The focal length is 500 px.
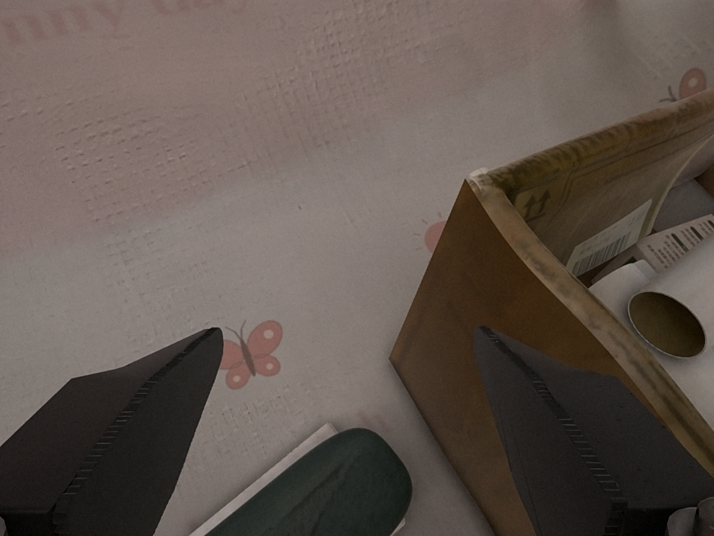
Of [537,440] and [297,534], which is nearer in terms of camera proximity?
[537,440]

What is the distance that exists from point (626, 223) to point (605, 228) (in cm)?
2.8

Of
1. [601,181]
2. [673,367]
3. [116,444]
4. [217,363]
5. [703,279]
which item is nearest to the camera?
[116,444]

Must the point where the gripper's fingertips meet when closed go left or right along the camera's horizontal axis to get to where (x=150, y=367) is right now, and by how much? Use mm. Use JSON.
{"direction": "left", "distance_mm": 31}

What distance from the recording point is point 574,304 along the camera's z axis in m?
0.174

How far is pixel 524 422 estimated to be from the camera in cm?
7.7

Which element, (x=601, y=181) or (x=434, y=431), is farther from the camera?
(x=434, y=431)

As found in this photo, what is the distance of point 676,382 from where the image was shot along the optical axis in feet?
0.941

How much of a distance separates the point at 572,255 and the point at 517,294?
13.1 cm

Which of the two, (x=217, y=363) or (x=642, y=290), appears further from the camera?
(x=642, y=290)

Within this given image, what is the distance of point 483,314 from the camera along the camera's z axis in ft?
0.735

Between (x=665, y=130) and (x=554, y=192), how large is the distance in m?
0.071

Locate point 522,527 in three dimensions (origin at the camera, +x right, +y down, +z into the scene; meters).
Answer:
(0.089, 0.140, 0.270)

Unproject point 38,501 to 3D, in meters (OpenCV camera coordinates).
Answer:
(-0.033, 0.024, 0.051)

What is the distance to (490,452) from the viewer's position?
270mm

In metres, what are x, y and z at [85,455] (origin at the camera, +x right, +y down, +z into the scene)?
(-0.032, 0.022, 0.058)

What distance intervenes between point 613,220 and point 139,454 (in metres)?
0.307

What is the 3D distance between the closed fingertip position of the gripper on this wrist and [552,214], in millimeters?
163

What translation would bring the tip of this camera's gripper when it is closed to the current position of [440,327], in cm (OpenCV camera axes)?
(4.7, 1.7, 15.6)

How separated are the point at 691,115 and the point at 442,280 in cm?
14.6

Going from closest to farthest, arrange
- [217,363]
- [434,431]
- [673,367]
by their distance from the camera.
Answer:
[217,363] < [673,367] < [434,431]

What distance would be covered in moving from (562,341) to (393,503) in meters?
0.134

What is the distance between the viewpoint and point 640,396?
16.0cm

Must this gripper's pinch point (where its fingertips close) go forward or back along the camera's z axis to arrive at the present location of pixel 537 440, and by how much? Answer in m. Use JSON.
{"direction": "back", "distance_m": 0.040}

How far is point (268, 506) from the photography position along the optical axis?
252 mm

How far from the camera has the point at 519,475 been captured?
8.0 cm

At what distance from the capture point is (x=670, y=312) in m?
0.299
